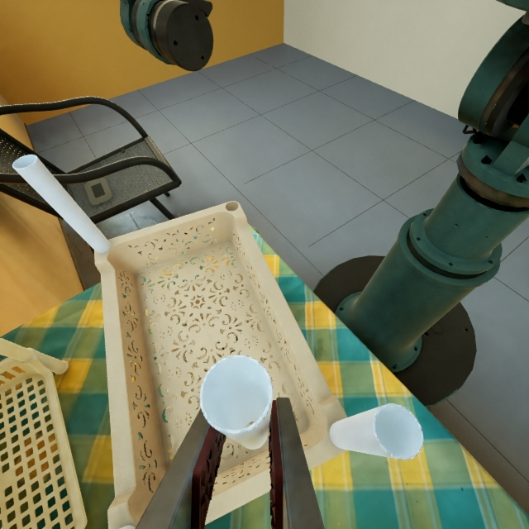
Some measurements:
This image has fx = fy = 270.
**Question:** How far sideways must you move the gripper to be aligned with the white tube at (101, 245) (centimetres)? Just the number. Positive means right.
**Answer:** -16.9

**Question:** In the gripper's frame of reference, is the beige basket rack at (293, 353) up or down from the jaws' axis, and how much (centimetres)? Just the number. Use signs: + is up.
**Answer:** -1.1

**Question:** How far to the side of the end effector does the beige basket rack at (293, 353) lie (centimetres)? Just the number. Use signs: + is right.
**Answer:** 3.3

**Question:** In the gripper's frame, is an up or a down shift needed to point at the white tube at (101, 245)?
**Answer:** up

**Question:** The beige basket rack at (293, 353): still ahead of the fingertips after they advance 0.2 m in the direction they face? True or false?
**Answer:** false

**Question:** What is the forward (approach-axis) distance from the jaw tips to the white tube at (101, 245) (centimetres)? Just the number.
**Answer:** 17.7

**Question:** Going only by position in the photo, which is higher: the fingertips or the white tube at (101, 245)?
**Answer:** the white tube at (101, 245)

